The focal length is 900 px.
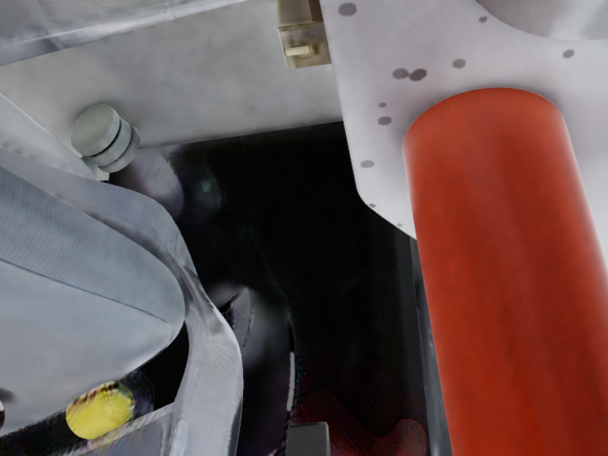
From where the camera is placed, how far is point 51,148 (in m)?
0.91

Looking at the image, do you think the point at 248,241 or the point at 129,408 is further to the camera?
the point at 248,241

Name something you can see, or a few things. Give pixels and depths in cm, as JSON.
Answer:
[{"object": "yellow toy", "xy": [94, 421], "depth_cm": 64.0}]

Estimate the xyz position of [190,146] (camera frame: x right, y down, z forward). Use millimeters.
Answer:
(-135, -98, 1078)

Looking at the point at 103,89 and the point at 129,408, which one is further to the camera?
the point at 103,89

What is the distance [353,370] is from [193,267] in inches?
11.00

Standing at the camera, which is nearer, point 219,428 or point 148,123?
point 219,428

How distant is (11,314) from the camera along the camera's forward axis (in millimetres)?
531

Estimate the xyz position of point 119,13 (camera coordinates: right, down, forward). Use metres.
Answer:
(-0.147, -0.171, 0.721)

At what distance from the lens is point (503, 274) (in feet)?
0.52

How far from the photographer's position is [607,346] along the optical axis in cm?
15.3

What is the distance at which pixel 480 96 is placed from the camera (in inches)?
7.00

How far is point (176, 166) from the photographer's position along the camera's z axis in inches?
41.86

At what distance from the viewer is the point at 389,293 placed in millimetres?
918

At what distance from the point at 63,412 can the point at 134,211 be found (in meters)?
0.21

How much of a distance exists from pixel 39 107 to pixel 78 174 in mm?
112

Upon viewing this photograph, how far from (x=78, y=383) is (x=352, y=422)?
0.872 ft

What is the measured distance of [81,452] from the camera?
26.47 inches
